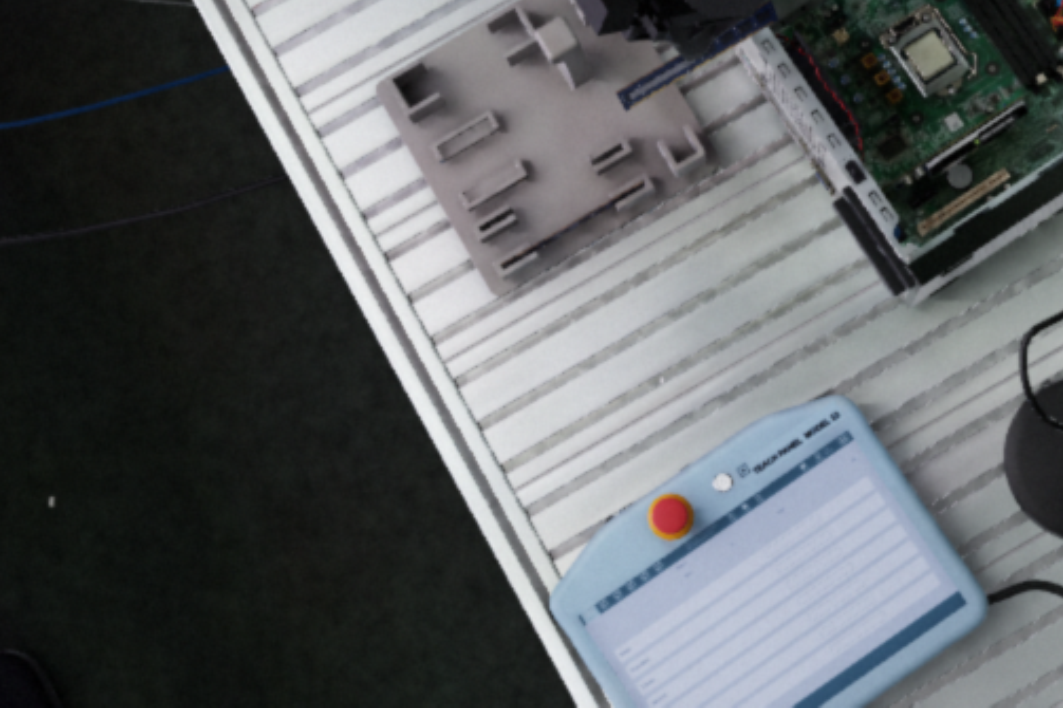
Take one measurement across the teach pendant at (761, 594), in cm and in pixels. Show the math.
Real span ≈ 28.9 cm
Endpoints: (610, 699), (914, 489)
Apparent span = √((914 - 610)² + (699 - 489)²) = 369 px
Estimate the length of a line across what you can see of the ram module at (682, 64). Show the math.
Real span ≈ 13.3 cm
Endpoints: (621, 101), (775, 9)
Apparent span = √((775 - 621)² + (101 - 9)²) = 179 px
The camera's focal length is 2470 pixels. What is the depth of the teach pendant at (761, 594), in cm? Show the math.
Depth = focal length × real span / apparent span = 2470 × 28.9 / 369 = 193.4 cm
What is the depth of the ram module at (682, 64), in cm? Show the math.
Depth = focal length × real span / apparent span = 2470 × 13.3 / 179 = 183.5 cm
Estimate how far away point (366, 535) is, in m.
2.798
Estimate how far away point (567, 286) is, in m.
2.033
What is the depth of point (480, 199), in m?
2.029
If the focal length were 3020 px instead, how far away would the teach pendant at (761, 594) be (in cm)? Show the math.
Depth = focal length × real span / apparent span = 3020 × 28.9 / 369 = 236.5 cm
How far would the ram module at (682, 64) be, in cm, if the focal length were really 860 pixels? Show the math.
Depth = focal length × real span / apparent span = 860 × 13.3 / 179 = 63.9 cm
